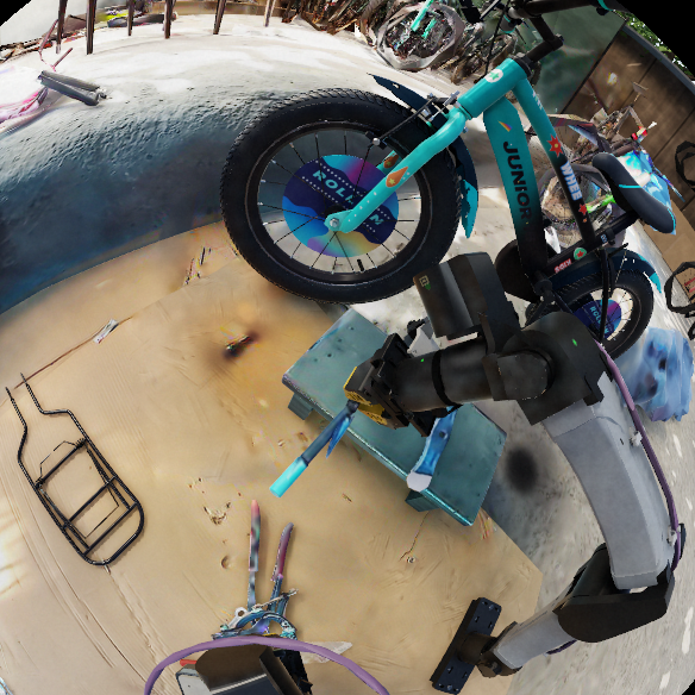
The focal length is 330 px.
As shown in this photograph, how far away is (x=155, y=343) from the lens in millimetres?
530

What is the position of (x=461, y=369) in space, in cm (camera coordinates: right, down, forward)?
(9.7, 1.7, 27.0)

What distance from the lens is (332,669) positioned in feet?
1.10

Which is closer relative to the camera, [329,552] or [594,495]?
[594,495]

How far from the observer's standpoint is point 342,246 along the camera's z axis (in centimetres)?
59.4

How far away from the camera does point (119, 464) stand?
0.40m

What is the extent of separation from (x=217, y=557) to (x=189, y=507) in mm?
87

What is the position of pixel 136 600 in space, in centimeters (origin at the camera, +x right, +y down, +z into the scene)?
(-30.2, 36.1, 30.3)

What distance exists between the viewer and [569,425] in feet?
0.63

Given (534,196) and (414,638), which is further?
(534,196)

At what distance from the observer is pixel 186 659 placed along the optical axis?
0.27 metres

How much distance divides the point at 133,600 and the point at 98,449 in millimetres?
246

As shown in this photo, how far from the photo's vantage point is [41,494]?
31.8 centimetres

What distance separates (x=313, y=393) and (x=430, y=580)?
39.8 centimetres

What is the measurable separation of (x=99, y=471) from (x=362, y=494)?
1.429 feet

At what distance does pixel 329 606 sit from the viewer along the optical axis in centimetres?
39.8

